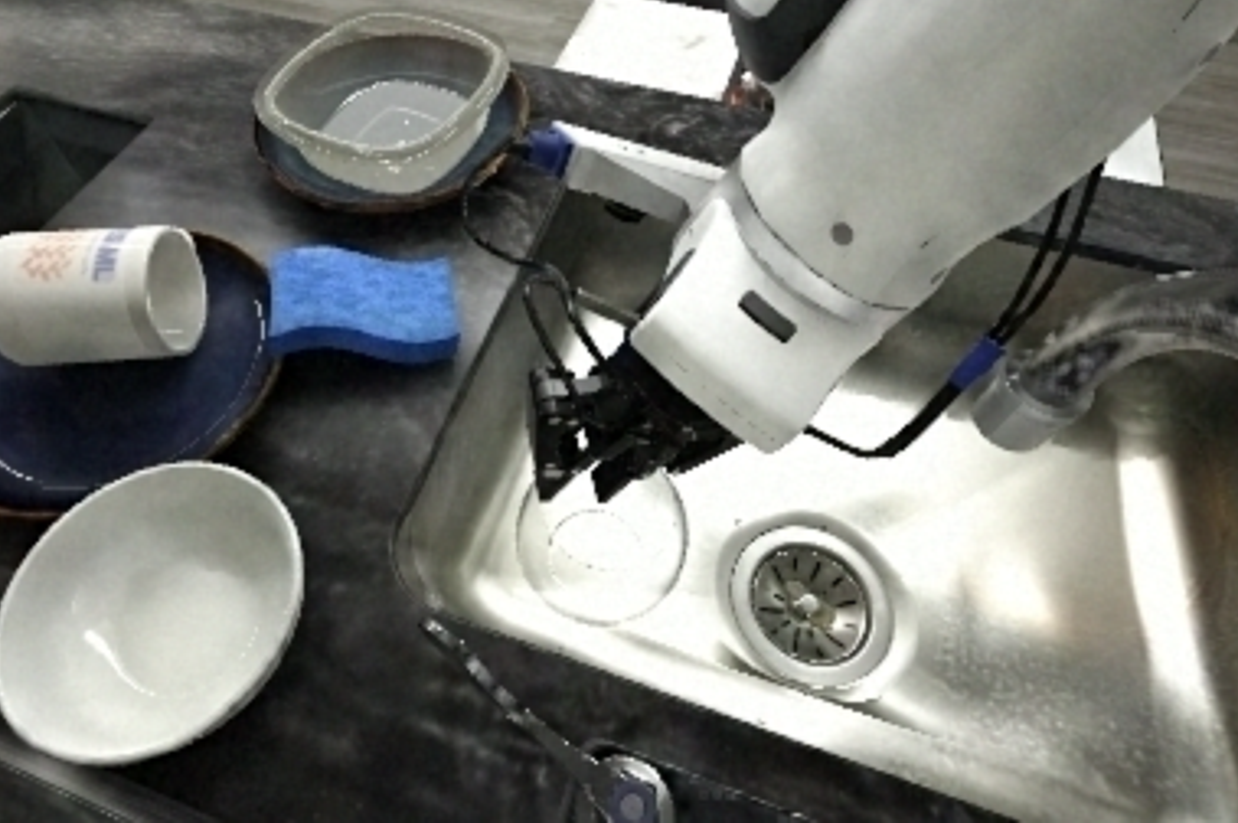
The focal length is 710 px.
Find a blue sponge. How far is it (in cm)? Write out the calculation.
Location: (370, 318)
Edge pixels: (271, 299), (456, 313)
Size in the image = sqrt((456 - 271)**2 + (313 - 299)**2) = 186 px
Real size ~ 11.4 cm
Distance = focal length * real size / size in the image = 710 * 11.4 / 186 = 43.5 cm
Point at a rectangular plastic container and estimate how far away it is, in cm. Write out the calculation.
Location: (400, 37)
Edge pixels: (297, 43), (476, 133)
Size in the image = sqrt((476 - 297)**2 + (133 - 43)**2) = 200 px
Real size ~ 16.8 cm
Distance = focal length * real size / size in the image = 710 * 16.8 / 200 = 59.6 cm
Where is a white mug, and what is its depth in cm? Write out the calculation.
Location: (21, 282)
Edge pixels: (86, 232), (93, 362)
Size in the image = sqrt((93 - 86)**2 + (362 - 232)**2) = 130 px
Real size ~ 7.7 cm
Distance = focal length * real size / size in the image = 710 * 7.7 / 130 = 42.1 cm
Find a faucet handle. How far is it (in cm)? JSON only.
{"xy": [599, 785], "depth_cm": 27.7}
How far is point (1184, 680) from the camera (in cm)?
48.0
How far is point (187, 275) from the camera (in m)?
0.478
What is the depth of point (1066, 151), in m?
0.198
